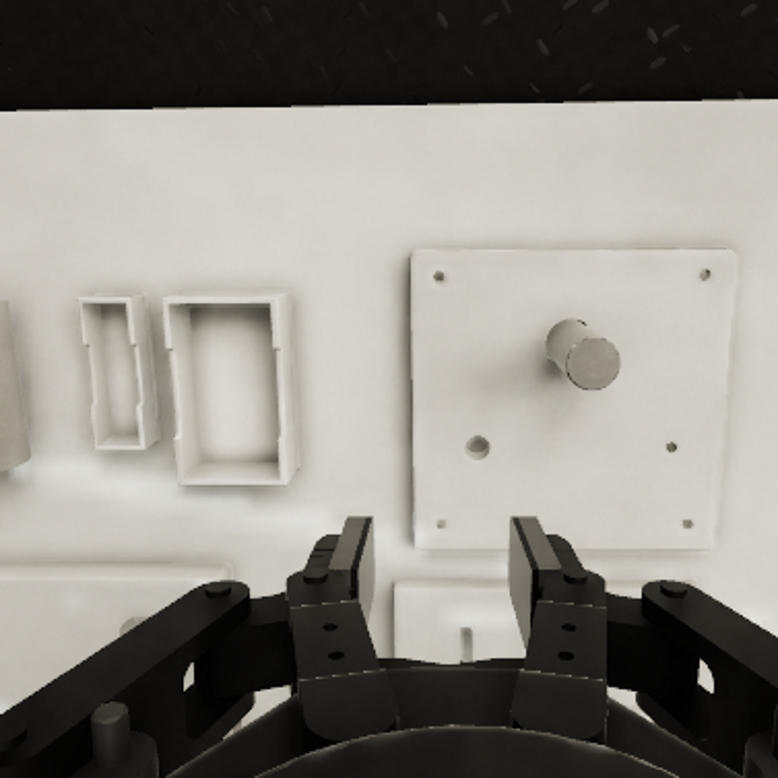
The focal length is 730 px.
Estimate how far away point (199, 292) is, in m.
0.261
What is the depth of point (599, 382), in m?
0.215
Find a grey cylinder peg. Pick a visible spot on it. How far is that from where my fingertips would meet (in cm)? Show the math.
Where the fingertips would meet: pixel (441, 559), depth ≈ 18.9 cm
Grey cylinder peg: pixel (580, 353), depth ≈ 21.3 cm
Forward = object depth − fingertip depth = 21.3 − 18.9 = 2.4 cm
Right of the fingertips ≈ 4.1 cm
Down from the fingertips ≈ -5.5 cm
Straight-line distance = √(forward² + right² + down²) = √(2.4² + 4.1² + (-5.5)²) = 7.3 cm
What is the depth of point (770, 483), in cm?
27.1
